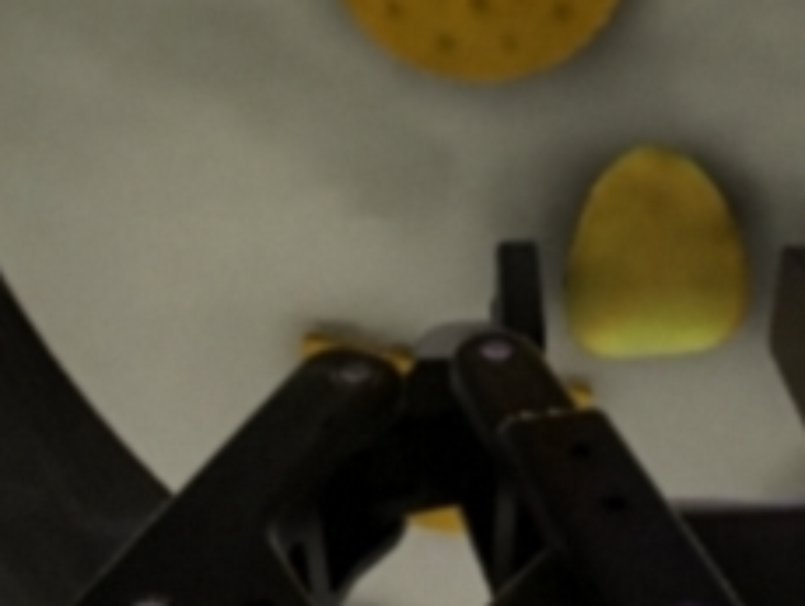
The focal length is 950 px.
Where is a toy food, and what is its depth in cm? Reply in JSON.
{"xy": [663, 236], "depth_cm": 16.6}
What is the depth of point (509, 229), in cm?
17.9
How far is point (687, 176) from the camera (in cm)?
16.2
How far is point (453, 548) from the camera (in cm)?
25.5
